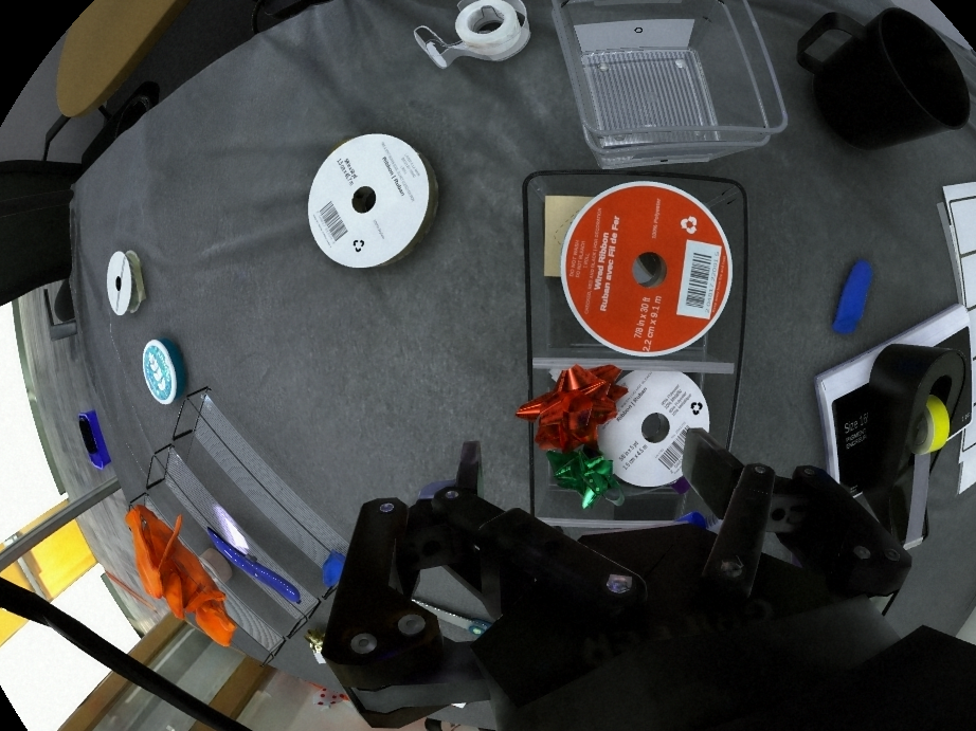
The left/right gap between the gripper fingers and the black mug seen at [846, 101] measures 7.4 in right.
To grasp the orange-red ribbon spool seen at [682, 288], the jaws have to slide right.
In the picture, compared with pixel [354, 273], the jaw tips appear lower.
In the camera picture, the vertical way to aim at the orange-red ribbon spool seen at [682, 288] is up.
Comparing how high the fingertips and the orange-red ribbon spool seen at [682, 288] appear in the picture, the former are lower.
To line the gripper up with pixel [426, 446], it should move 3.8 in left and 2.6 in down.
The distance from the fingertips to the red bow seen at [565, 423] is 2.0 in.
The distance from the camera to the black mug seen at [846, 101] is 5.5 in.
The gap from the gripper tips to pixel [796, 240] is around 8.8 in.
